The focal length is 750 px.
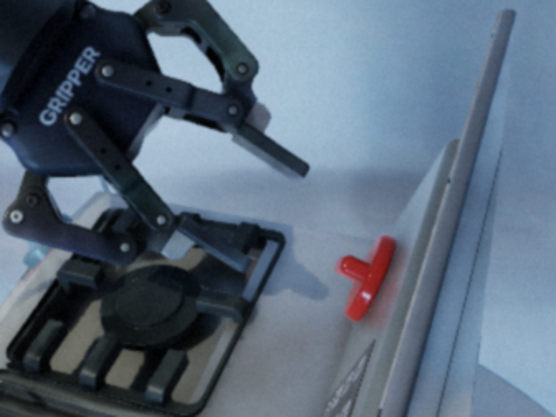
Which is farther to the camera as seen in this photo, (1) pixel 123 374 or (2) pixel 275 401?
(1) pixel 123 374

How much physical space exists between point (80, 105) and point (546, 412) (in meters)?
0.572

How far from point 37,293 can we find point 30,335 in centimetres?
2.6

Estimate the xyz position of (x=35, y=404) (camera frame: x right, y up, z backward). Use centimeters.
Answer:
(-11.5, -9.3, -35.0)

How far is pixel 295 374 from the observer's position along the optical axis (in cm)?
35.0

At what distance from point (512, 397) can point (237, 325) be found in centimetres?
45.3

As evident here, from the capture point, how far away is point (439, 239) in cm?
20.4

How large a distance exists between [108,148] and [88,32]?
5.3 centimetres

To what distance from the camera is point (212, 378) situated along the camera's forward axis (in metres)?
0.350

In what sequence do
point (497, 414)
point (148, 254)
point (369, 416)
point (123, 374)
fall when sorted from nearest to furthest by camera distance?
point (369, 416), point (123, 374), point (148, 254), point (497, 414)

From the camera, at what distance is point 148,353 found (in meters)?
0.396

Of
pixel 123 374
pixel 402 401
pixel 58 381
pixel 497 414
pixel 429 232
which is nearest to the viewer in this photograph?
pixel 402 401

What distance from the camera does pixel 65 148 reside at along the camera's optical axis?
0.323 metres

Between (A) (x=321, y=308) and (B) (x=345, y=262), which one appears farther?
(A) (x=321, y=308)

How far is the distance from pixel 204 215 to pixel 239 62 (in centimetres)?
12.3

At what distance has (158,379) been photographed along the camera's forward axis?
0.344 m

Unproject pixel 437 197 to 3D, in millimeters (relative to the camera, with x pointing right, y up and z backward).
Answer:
(66, 4, -312)

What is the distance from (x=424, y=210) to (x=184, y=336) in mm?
147

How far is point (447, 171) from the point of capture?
0.322m

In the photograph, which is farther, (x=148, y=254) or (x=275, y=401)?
(x=148, y=254)

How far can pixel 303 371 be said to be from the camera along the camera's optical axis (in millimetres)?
351

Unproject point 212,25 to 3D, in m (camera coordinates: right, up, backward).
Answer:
(-0.029, 0.082, -0.335)

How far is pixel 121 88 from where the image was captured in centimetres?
32.3
